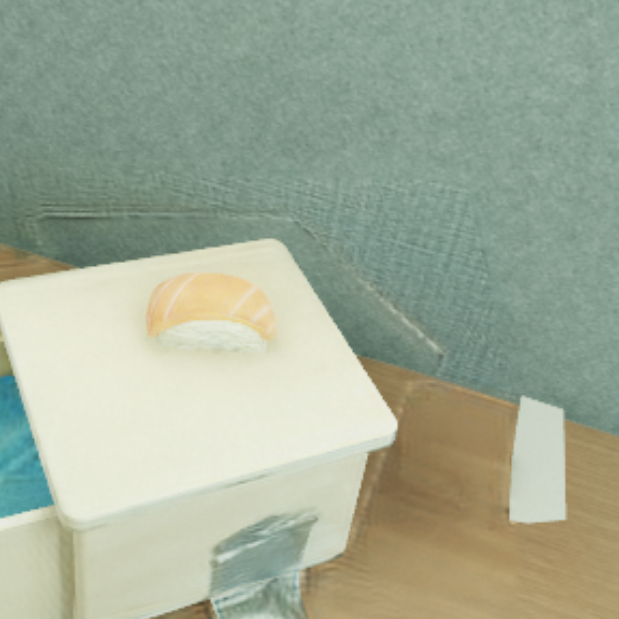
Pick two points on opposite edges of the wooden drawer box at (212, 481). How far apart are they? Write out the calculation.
Physical span ≈ 14.5 cm
Endpoints: (60, 521), (395, 434)
Span in the image = √((395 − 60)² + (521 − 434)²) = 346 px
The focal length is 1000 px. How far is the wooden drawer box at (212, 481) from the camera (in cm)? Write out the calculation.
Depth = focal length × physical span ÷ span in the image = 1000 × 14.5 ÷ 346 = 41.9 cm
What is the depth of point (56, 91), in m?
0.59
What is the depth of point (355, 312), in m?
0.63
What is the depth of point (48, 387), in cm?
43.2
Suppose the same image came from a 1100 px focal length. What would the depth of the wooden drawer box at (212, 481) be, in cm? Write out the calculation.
Depth = focal length × physical span ÷ span in the image = 1100 × 14.5 ÷ 346 = 46.1 cm
